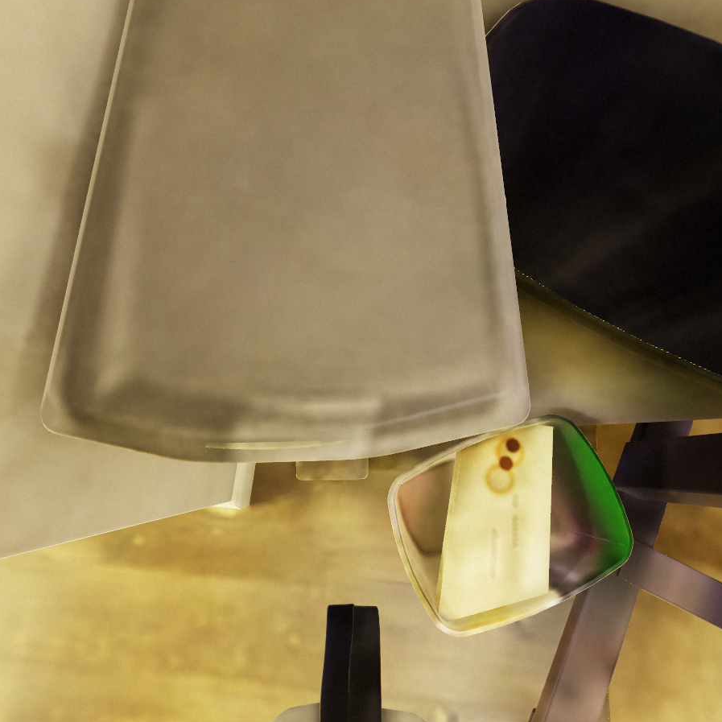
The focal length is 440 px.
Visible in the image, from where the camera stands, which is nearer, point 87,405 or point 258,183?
point 87,405

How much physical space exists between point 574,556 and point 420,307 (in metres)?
0.500

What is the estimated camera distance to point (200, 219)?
0.734 ft

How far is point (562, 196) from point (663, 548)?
626 millimetres

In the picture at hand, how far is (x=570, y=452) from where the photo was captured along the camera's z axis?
0.571 meters

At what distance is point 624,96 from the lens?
479 millimetres

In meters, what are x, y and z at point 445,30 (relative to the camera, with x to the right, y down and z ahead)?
(0.050, -0.196, 0.259)

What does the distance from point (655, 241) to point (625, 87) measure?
230mm

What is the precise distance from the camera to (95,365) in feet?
0.672

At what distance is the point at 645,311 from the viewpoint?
698 mm

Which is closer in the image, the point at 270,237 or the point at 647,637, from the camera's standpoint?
the point at 270,237

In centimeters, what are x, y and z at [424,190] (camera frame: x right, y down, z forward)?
(3.3, -9.0, 23.1)

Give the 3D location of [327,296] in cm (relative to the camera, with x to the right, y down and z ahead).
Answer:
(-1.7, -3.2, 21.6)

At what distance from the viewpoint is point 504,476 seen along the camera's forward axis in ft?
1.758

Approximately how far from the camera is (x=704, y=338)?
564 mm

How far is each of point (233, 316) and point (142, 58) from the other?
0.553ft

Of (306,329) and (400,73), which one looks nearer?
(306,329)

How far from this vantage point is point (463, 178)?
0.768 ft

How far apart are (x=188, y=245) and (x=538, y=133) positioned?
515 millimetres

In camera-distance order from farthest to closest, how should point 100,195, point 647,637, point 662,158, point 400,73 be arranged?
point 647,637
point 662,158
point 400,73
point 100,195

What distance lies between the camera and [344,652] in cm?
10.9

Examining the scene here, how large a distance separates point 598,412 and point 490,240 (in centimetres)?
39.8

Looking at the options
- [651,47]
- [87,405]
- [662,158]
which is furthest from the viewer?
[662,158]
